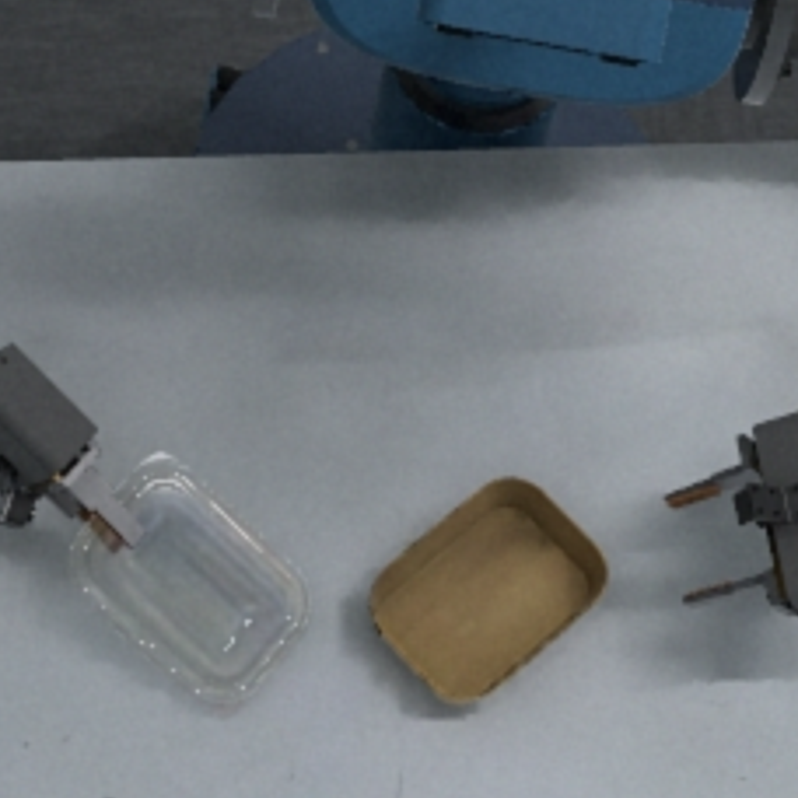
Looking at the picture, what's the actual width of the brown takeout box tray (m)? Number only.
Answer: 0.16
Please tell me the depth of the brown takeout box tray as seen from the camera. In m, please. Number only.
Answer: 1.87
